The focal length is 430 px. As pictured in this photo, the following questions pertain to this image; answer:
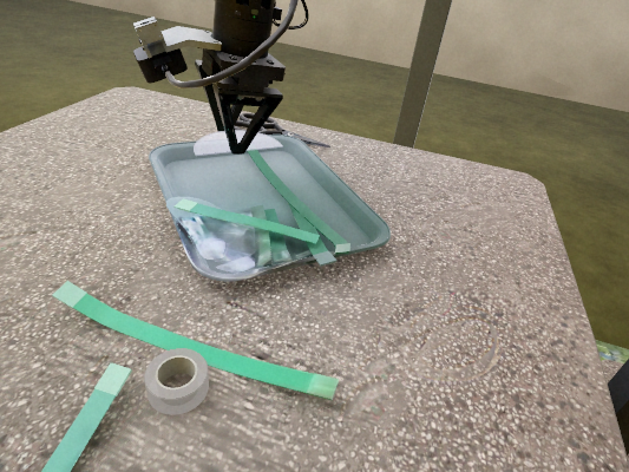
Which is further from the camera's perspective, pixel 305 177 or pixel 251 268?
pixel 305 177

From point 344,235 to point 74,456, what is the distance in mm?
307

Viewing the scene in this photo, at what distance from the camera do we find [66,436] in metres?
0.259

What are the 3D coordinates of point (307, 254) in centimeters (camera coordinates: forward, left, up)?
(43.5, 0.7, -1.9)

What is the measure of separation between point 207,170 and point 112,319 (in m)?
0.265

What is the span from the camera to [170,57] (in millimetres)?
406

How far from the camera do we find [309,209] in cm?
49.1

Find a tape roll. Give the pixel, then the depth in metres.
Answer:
[195,364], 0.296 metres

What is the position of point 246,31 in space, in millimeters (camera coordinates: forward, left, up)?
(406, 64, 194)

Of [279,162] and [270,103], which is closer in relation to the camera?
[270,103]

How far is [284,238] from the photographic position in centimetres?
45.2

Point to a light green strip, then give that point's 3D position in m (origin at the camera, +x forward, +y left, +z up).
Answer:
[320, 389], at (0.295, -0.004, -0.106)

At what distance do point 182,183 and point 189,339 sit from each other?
245 millimetres

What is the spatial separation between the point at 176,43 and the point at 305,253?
0.757ft

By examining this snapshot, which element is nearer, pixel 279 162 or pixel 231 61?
pixel 231 61

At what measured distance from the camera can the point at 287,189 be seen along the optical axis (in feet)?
1.739

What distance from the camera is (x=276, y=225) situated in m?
0.433

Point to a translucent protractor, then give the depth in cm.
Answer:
(215, 144), 48.1 cm

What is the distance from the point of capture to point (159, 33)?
376 millimetres

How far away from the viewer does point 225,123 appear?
1.444 ft
